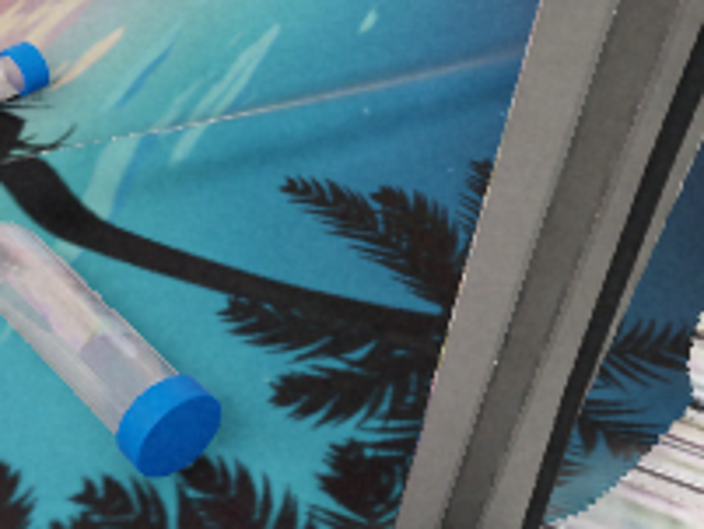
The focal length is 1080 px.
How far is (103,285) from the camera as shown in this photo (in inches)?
15.97

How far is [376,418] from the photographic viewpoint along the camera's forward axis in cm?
37.6

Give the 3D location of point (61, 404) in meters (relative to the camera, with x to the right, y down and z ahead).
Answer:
(-0.097, 0.048, 0.363)

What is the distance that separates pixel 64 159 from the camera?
16.78 inches

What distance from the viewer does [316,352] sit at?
0.395 meters

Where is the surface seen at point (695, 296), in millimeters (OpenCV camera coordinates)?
(143, 14, 444)

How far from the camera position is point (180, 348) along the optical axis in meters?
0.387

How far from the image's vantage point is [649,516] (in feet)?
1.189

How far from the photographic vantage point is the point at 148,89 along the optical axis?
0.499 meters

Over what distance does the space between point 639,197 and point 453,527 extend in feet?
0.405

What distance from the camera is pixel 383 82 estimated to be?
524 mm

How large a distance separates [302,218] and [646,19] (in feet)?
0.949
